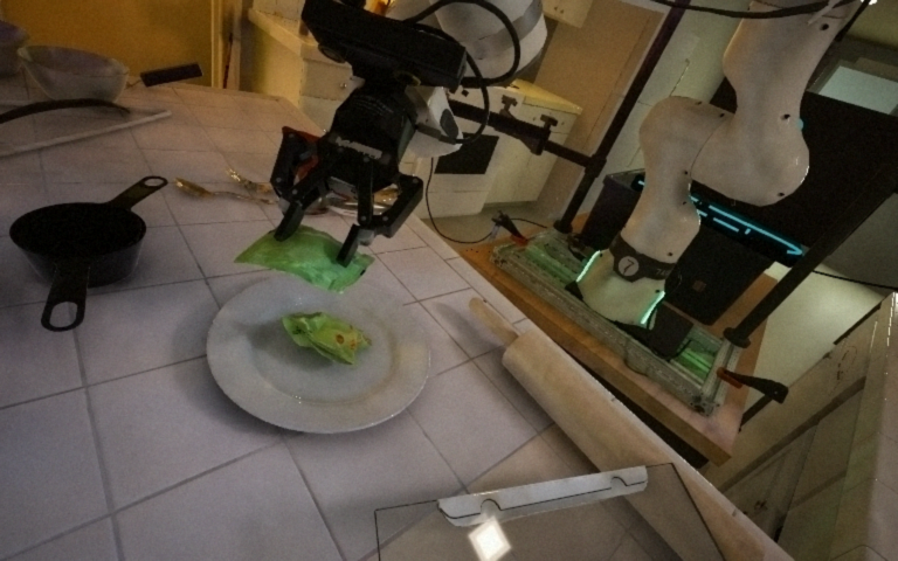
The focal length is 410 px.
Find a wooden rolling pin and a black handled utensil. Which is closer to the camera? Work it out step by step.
Wooden rolling pin: pixel (548, 385), depth ≈ 43.0 cm
Black handled utensil: pixel (150, 77), depth ≈ 79.9 cm
Depths: 43.0 < 79.9
Closer: wooden rolling pin
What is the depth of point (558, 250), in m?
1.03
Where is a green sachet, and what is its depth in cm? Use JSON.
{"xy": [320, 249], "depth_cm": 35.9}
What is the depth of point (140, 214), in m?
0.51
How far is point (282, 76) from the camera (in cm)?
194.4
